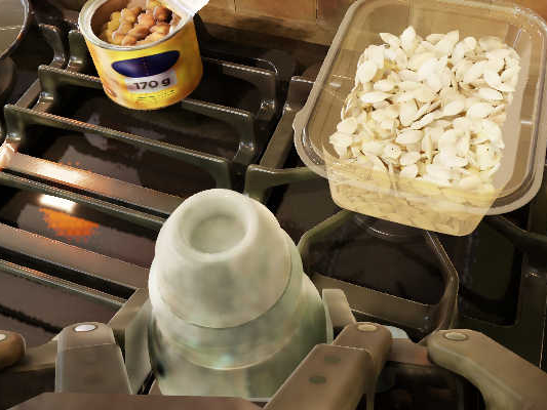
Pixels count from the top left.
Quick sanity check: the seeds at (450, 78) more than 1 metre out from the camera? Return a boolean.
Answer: false
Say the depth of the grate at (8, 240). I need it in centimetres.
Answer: It's about 44.4 centimetres away.
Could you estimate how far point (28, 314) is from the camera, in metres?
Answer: Point (28, 314) sits about 0.437 metres away.
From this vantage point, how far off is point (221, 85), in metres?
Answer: 0.570 metres from the camera.
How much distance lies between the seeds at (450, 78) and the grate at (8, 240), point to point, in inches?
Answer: Roughly 13.5 inches in a straight line.
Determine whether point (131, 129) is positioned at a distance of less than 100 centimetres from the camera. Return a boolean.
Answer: true
